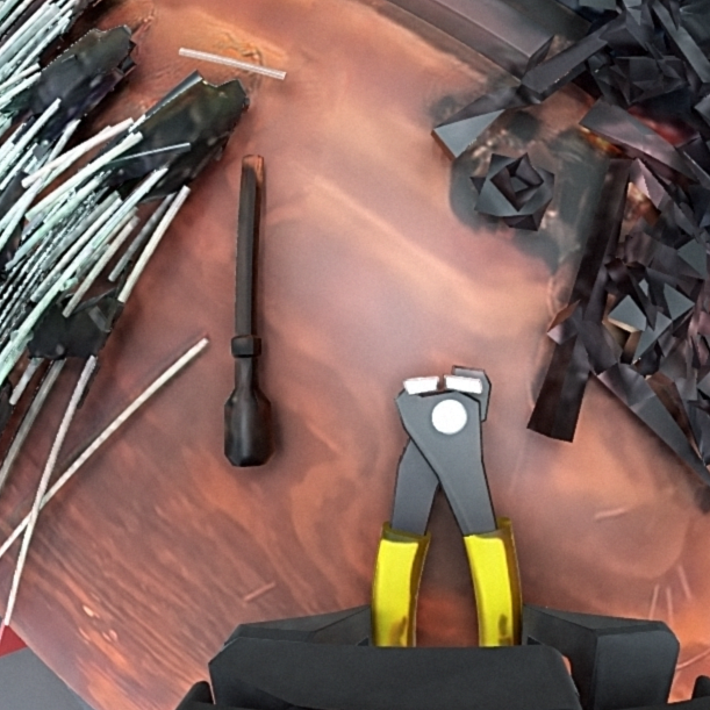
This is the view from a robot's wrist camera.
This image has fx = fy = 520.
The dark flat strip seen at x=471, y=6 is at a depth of 14.5cm.
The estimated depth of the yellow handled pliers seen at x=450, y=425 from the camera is 14.7cm.
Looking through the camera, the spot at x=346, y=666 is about 8.4cm away.
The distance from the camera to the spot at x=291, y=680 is 8.1cm.
